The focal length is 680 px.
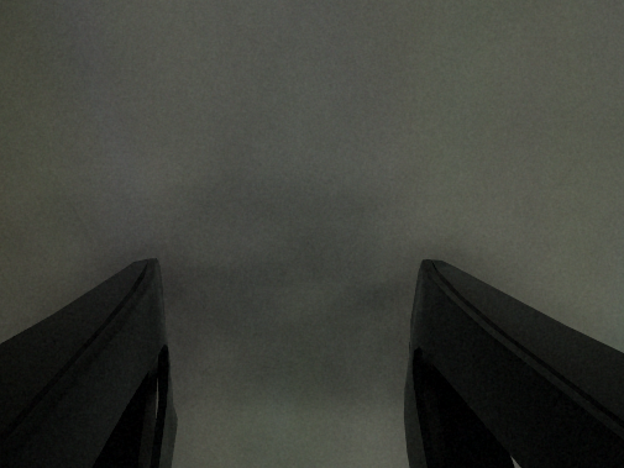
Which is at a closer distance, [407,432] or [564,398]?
[564,398]

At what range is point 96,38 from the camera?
9.0cm

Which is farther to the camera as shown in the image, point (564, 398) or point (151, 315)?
point (151, 315)

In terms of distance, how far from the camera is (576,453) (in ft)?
0.16

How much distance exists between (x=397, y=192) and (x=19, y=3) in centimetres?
5.8

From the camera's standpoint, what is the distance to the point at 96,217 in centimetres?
9.9

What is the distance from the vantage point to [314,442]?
11.1 centimetres

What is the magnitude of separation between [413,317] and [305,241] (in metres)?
0.02

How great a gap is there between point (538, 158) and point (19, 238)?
0.256 ft

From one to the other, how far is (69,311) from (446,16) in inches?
2.44

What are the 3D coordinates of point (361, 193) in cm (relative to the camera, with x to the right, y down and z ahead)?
(0.7, -0.6, 9.9)

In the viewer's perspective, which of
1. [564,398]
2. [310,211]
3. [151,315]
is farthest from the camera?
[310,211]

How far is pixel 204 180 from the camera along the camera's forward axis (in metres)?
0.10

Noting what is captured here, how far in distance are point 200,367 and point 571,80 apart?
68 mm

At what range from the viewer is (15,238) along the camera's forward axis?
0.335 ft

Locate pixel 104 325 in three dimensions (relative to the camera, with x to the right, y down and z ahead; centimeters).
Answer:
(-1.9, 0.8, 6.2)

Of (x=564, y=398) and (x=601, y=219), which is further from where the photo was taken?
(x=601, y=219)

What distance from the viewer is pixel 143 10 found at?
0.09 meters

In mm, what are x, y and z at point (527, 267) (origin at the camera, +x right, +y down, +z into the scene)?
(32, 5, 106)

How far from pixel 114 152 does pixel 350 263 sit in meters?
0.04

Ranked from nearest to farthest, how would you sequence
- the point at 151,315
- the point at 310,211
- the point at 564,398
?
the point at 564,398, the point at 151,315, the point at 310,211

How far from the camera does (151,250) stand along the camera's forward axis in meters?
0.10

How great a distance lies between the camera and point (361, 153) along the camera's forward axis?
0.319 ft
